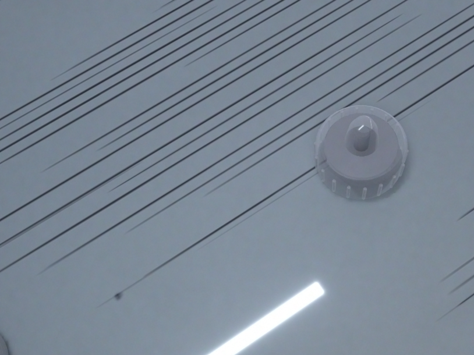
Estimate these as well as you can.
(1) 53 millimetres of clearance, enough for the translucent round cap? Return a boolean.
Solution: true
